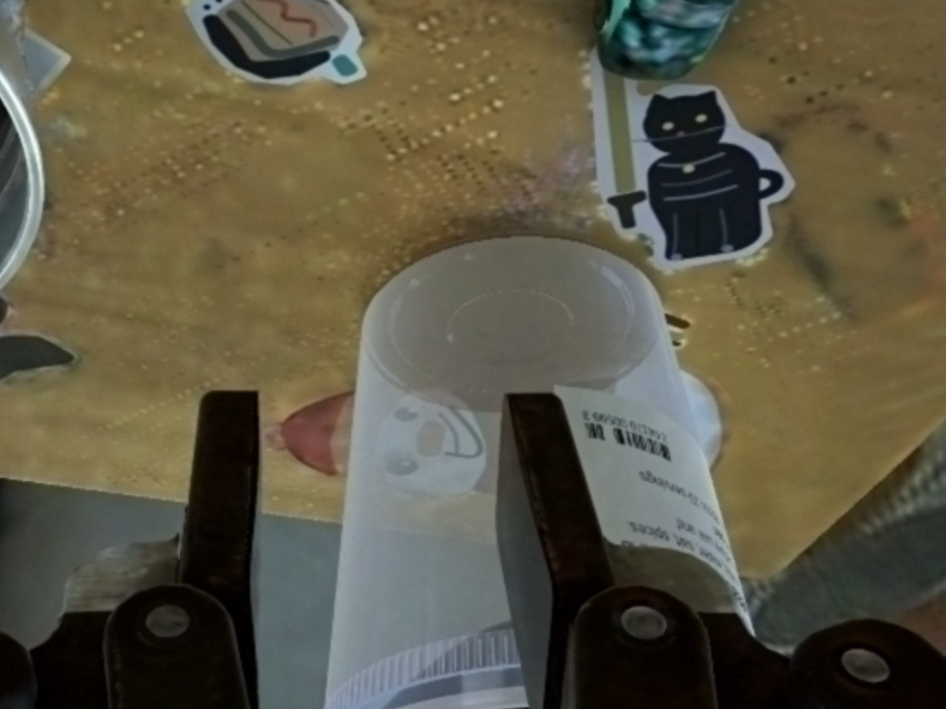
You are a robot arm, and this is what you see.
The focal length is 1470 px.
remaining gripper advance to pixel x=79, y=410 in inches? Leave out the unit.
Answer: 9.7
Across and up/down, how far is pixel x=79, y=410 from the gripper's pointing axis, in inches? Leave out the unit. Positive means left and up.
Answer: 3.1, -6.2
